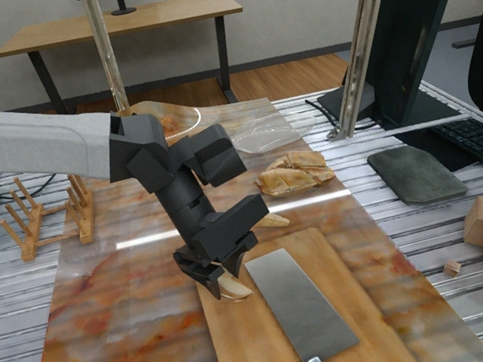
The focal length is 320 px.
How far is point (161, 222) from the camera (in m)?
0.662
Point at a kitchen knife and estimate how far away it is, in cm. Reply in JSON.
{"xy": [284, 296], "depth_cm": 48.3}
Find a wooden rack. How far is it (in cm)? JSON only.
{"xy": [35, 225], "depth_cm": 68.1}
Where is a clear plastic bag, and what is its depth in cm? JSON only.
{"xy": [248, 141], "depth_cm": 79.8}
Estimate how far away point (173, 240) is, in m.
0.621
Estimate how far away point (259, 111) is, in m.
0.967
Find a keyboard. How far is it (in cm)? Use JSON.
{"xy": [463, 140], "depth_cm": 70.7}
